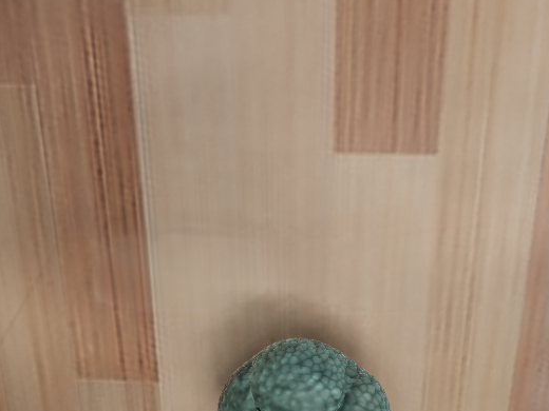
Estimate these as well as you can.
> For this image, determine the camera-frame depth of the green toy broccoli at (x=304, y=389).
Somewhere near 18.2 centimeters.
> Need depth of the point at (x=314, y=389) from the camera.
Roughly 18.2 centimeters.
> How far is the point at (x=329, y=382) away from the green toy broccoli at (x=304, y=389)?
It comes to 0.8 centimeters.
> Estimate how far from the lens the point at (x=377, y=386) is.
Its depth is about 19.1 centimeters.
